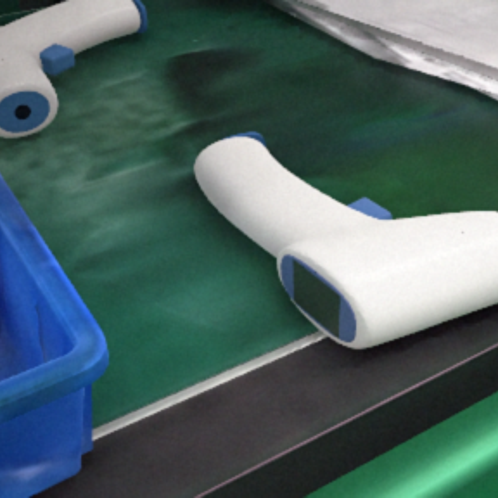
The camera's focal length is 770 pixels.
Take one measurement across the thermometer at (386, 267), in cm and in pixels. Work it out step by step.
Actual size ~ 12.2 cm
Endpoints: (219, 212), (496, 303)
Size in pixels = sqrt((496 - 219)**2 + (303 - 212)**2) = 292 px
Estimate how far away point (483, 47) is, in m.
0.467
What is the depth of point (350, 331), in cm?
27.6
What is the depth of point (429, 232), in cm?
29.3
